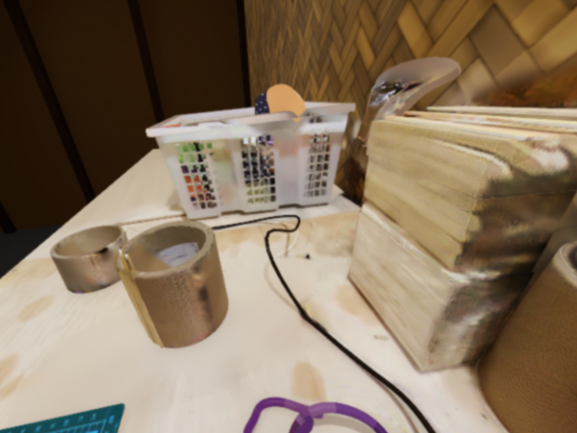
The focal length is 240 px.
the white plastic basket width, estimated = 33.3 centimeters
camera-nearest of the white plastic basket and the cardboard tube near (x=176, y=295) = the cardboard tube
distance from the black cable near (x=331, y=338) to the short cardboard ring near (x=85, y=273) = 30.3 centimeters
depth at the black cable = 23.1 centimeters
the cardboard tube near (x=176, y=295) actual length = 13.0 centimeters
